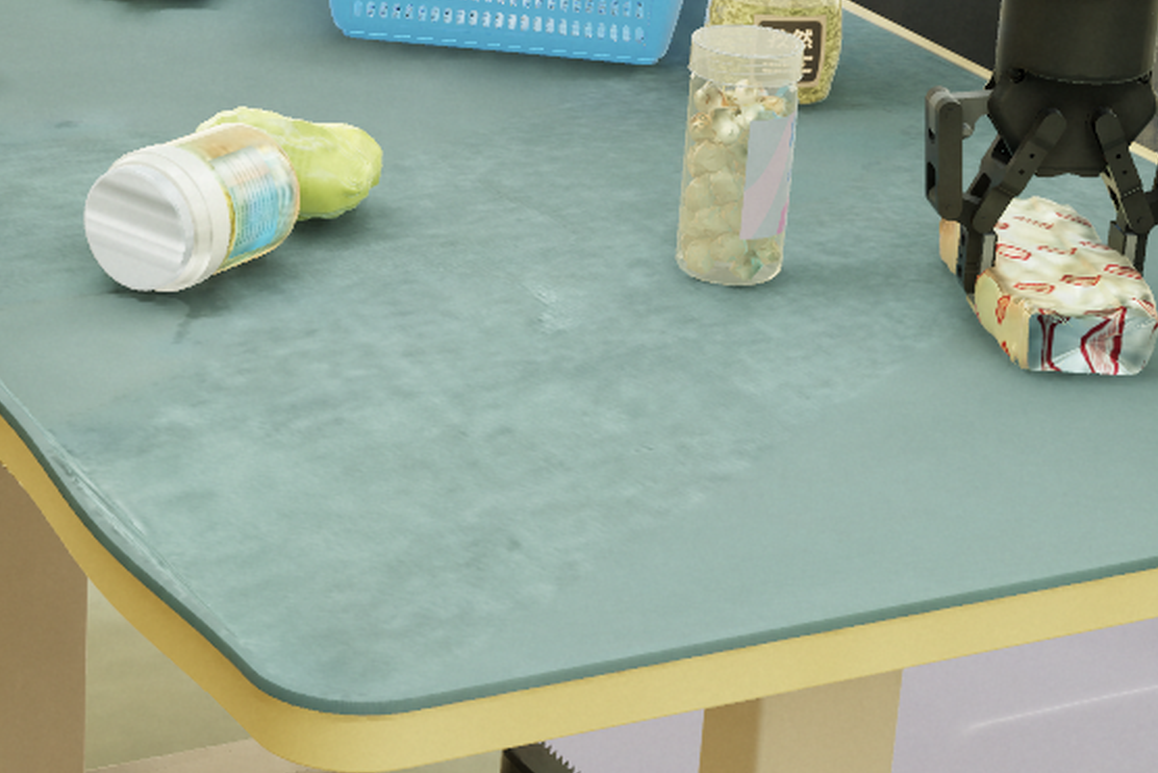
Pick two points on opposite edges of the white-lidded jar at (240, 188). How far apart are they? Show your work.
True size ≈ 6.5 cm
Edge pixels: (215, 125), (266, 252)
Size in pixels = √((266 − 215)² + (252 − 125)²) = 137 px
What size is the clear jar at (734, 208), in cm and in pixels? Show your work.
True size ≈ 10.1 cm
Edge pixels: (729, 285), (744, 85)
Size in pixels = √((744 − 729)² + (285 − 85)²) = 201 px
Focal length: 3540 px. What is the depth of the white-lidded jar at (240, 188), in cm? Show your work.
Distance from the camera = focal length × true size / size in pixels = 3540 × 6.5 / 137 = 168.0 cm
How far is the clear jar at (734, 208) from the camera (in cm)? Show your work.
Distance from the camera = focal length × true size / size in pixels = 3540 × 10.1 / 201 = 177.9 cm
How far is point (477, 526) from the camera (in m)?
1.44
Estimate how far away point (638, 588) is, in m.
1.40
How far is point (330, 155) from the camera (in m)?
1.73
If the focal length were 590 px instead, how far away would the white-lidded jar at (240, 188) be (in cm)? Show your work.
Distance from the camera = focal length × true size / size in pixels = 590 × 6.5 / 137 = 28.0 cm
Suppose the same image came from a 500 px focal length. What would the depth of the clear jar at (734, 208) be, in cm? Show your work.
Distance from the camera = focal length × true size / size in pixels = 500 × 10.1 / 201 = 25.1 cm
